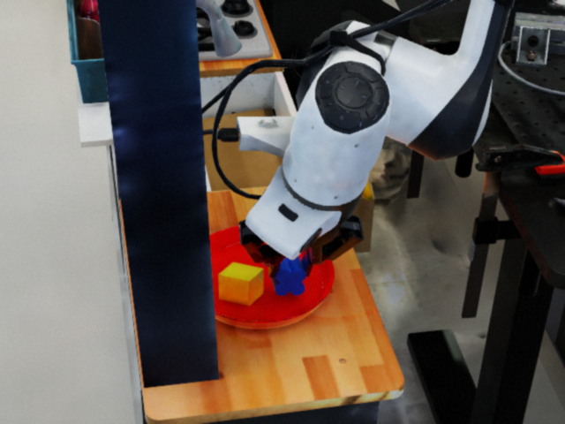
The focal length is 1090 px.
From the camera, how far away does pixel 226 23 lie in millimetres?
1498

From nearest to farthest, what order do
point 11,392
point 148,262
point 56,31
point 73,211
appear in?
1. point 148,262
2. point 11,392
3. point 73,211
4. point 56,31

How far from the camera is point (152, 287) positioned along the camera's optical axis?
43.21 inches

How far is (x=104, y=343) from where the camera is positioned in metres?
2.042

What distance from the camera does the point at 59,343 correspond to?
2.040 m

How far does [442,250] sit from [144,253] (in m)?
1.295

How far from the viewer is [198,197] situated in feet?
3.411

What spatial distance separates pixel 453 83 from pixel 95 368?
45.34 inches

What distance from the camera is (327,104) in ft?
3.196

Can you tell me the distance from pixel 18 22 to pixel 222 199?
1.761 meters

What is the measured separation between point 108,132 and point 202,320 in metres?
0.371

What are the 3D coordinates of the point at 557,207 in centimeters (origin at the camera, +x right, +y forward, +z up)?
(31.4, 124.1, 0.6)

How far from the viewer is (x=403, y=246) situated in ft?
7.486

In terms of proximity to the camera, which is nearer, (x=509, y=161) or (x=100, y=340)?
(x=509, y=161)

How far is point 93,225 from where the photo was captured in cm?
231.7

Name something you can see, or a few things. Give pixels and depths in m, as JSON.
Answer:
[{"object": "yellow block", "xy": [237, 280], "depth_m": 1.268}, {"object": "stove knob", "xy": [244, 25], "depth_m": 1.793}, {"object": "grey tap", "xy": [221, 28], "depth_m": 1.495}]

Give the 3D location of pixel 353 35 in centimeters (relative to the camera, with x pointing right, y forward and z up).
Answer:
(6.8, 104.0, 16.9)

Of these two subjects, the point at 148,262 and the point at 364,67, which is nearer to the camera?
the point at 364,67
